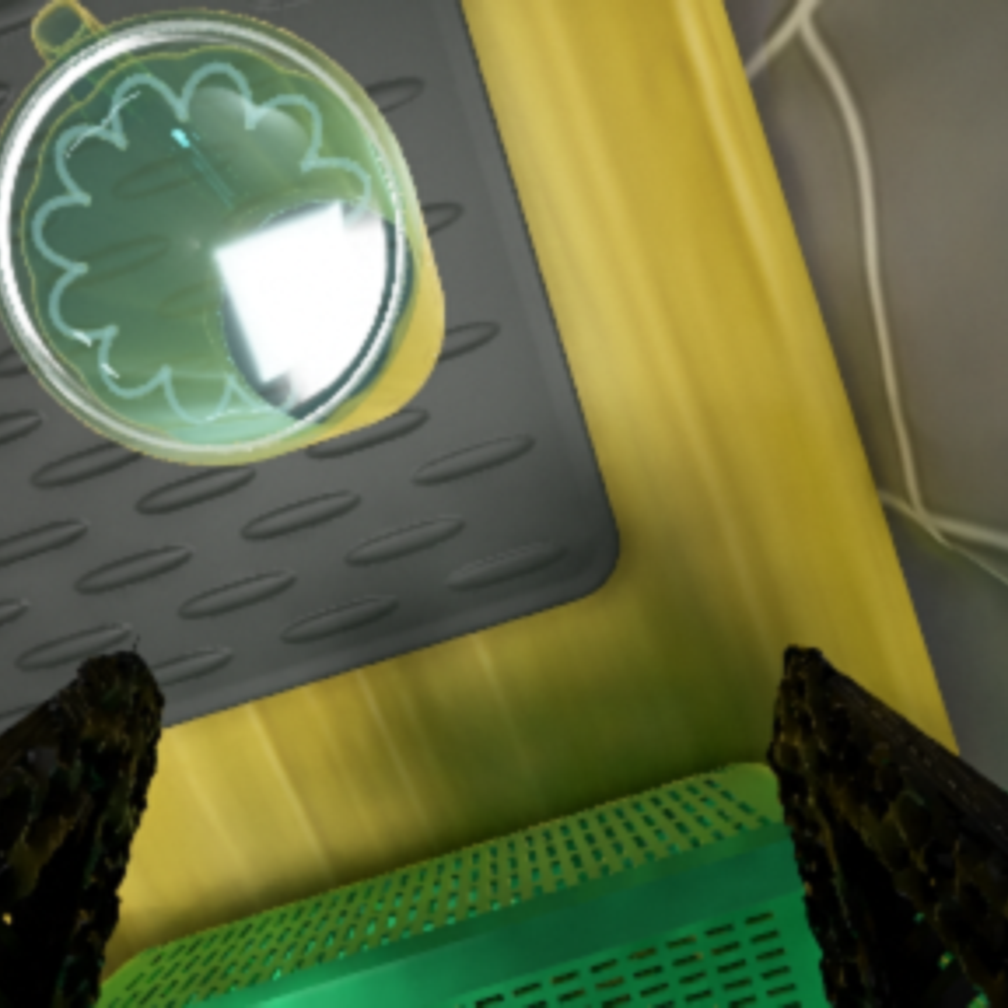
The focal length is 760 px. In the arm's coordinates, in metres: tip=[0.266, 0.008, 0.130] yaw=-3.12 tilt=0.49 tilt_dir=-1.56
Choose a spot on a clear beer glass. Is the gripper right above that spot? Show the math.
Clear beer glass: pixel (204, 183)
Going straight down, the gripper lands at: (457, 504)
Gap right in the image ~ -0.041 m
Gap up in the image ~ 0.074 m
Image right, in the arm's axes = (cos(yaw), sin(yaw)) = (cos(-3.12), sin(-3.12)) = (-1.000, -0.022)
Image up, in the arm's axes = (-sin(yaw), cos(yaw)) = (0.022, -1.000)
Move = gap right * image right + gap up * image up = -0.041 * (-1.000, -0.022) + 0.074 * (0.022, -1.000) = (0.043, -0.073) m
New position = tip + move = (0.266, 0.008) + (0.043, -0.073) = (0.309, -0.065) m
Distance to move = sqrt(0.043**2 + (-0.073)**2) = 0.085 m
Lined up (within 0.02 m)? 0.085 >= 0.02, so no
